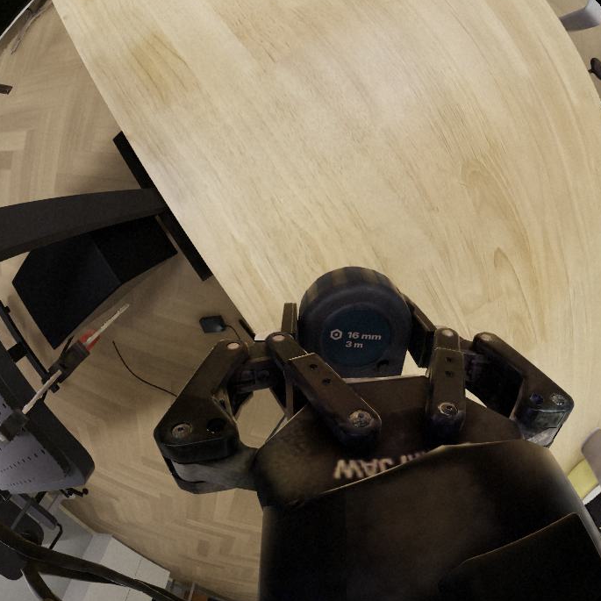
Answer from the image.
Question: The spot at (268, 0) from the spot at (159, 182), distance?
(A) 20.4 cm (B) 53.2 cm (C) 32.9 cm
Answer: A

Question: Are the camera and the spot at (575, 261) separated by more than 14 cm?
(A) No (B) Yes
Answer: B

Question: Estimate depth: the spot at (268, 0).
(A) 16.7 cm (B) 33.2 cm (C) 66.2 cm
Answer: A

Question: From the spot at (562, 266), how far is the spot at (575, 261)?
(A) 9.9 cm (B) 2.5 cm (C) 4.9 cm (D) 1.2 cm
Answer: B

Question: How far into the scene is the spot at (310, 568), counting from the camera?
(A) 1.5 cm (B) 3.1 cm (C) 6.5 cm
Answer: B

